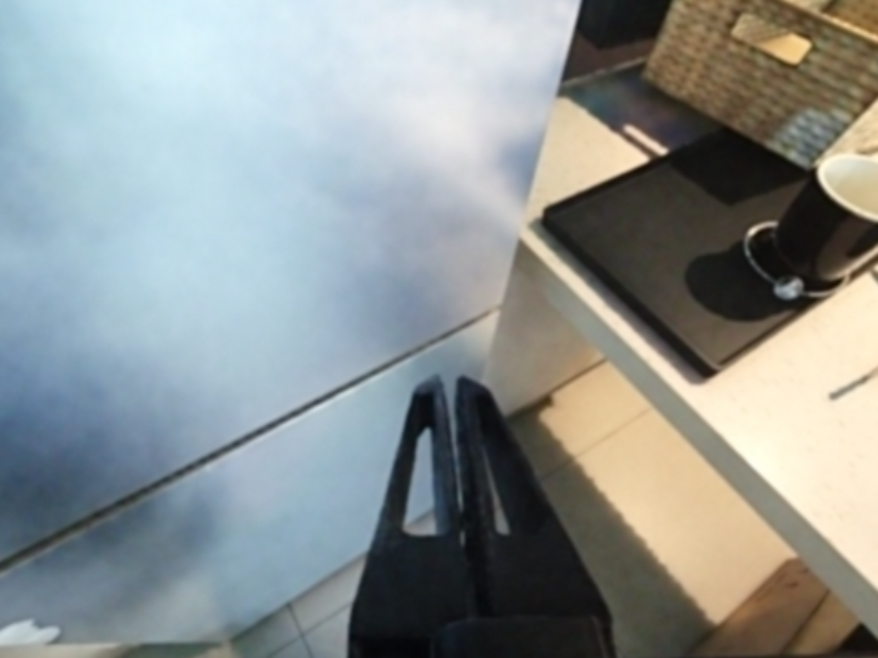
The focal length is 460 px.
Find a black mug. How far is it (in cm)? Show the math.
Location: (825, 208)
Endpoints: (808, 181), (868, 258)
Size in the image = √((868 - 808)² + (258 - 181)²) = 98 px
Real size ≈ 8.6 cm
Depth = focal length × real size / size in the image = 460 × 8.6 / 98 = 40.4 cm
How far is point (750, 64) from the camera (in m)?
0.52
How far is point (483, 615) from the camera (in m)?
0.07
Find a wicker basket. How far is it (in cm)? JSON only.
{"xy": [750, 52], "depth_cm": 51.5}
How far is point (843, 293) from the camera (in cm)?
47.5
